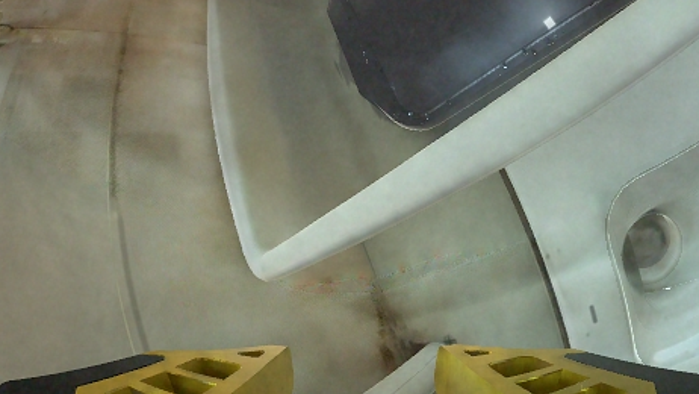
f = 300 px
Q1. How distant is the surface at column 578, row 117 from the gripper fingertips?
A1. ~4.2 inches

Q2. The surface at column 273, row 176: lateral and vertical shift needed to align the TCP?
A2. Left 3.6 inches / up 1.4 inches

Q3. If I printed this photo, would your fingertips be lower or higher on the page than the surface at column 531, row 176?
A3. Lower

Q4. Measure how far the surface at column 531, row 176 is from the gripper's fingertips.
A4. ~9.2 inches

